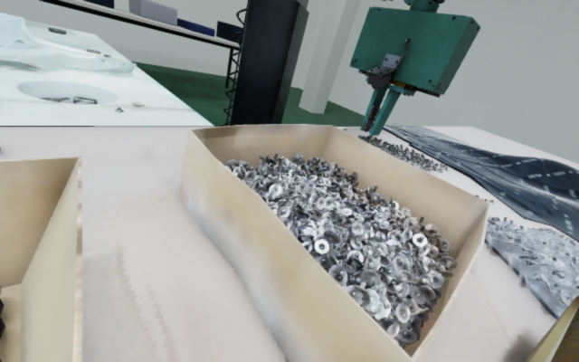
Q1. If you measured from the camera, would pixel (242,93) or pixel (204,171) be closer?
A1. Pixel (204,171) is closest.

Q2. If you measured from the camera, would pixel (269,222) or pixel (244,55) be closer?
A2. Pixel (269,222) is closest.

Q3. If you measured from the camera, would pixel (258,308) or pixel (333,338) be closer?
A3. Pixel (333,338) is closest.

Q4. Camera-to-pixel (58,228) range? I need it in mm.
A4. The depth is 79mm.

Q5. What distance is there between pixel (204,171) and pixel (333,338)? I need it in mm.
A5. About 103mm.

